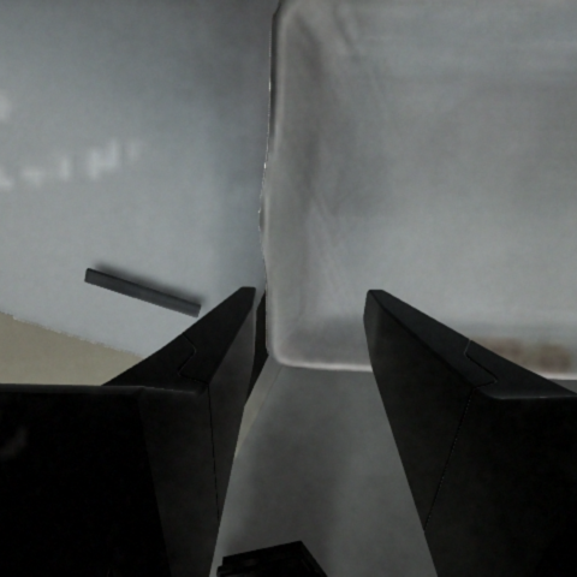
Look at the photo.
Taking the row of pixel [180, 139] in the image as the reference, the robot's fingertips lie below it.
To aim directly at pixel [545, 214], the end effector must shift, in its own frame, up.
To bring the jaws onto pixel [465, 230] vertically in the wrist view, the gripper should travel 0.7 centimetres up.
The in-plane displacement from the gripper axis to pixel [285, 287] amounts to 0.6 centimetres to the left and 1.5 centimetres down.
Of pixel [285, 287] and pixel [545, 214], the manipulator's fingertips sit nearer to pixel [285, 287].
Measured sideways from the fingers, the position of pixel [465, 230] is 6.1 centimetres to the right.
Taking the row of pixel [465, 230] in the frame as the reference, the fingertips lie below it.
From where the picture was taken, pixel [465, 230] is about 14.7 centimetres away.
